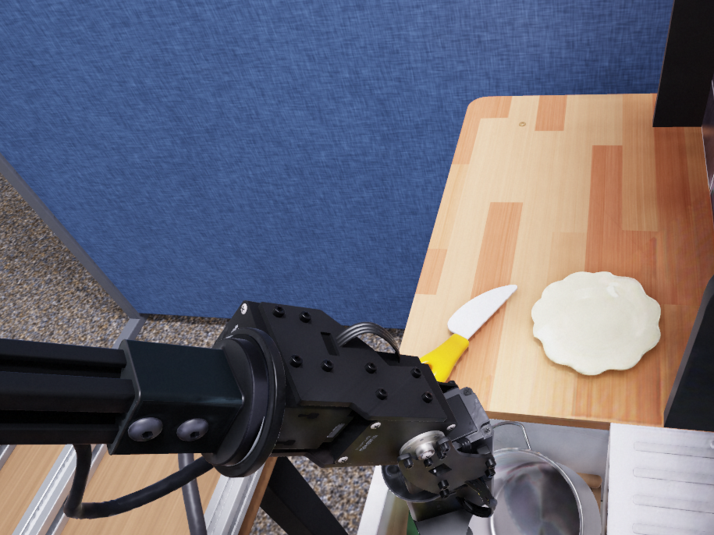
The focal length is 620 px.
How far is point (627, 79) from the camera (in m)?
0.677
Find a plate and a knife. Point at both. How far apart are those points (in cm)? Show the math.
Plate: at (574, 325), depth ≈ 47.2 cm
Knife: at (471, 311), depth ≈ 49.2 cm
Offset across the image ≈ 7.8 cm
Depth offset = 49.2 - 47.2 = 2.0 cm
Distance = √(offset across the image² + depth offset²) = √(7.8² + 2.0²) = 8.1 cm
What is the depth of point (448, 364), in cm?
45.5
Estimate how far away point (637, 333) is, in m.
0.453
